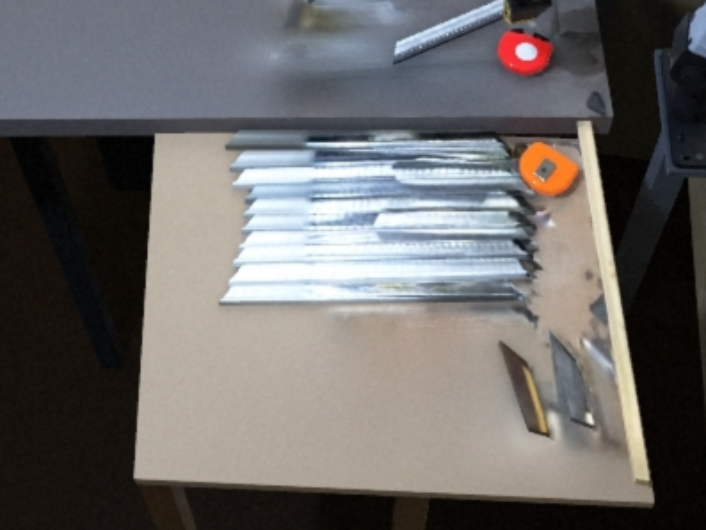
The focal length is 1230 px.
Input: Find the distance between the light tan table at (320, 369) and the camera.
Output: 1.55 meters.
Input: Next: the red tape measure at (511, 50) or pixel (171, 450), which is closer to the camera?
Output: Pixel (171, 450).
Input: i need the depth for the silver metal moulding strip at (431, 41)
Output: 1.75 meters.
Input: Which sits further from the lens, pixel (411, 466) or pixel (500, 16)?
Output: Pixel (500, 16).
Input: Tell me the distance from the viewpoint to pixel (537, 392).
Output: 1.53 meters.
